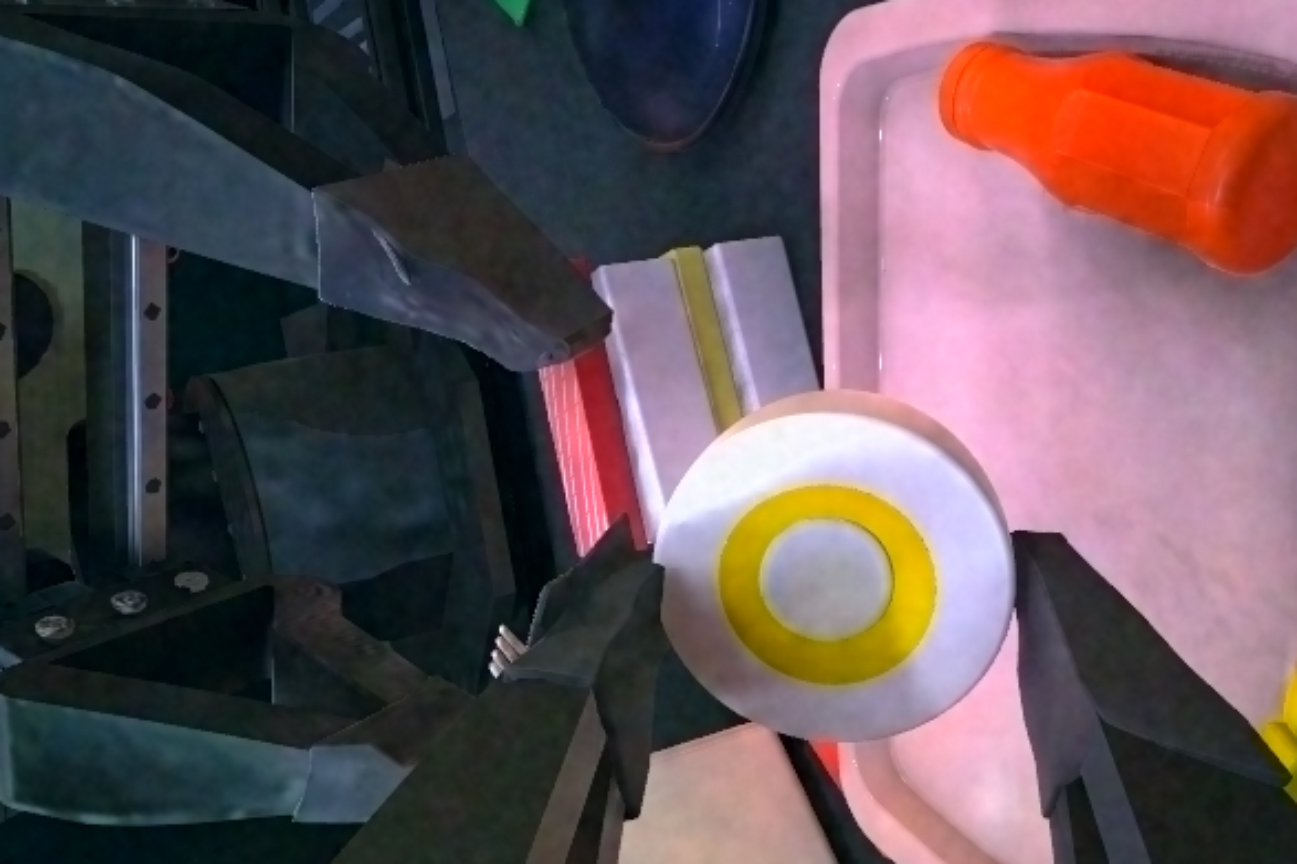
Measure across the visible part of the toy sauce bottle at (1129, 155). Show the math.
Actual size ≈ 2.6 cm
Edges: (1114, 218), (1153, 64)
Size in the image = √((1153 − 1114)² + (218 − 64)²) = 159 px
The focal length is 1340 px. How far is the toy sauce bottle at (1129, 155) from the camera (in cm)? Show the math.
Depth = focal length × actual size / size in the image = 1340 × 2.6 / 159 = 21.9 cm
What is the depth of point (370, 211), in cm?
15.3
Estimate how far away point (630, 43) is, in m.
0.377
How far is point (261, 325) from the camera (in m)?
0.772
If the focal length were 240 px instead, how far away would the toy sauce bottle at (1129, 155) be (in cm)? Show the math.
Depth = focal length × actual size / size in the image = 240 × 2.6 / 159 = 3.9 cm
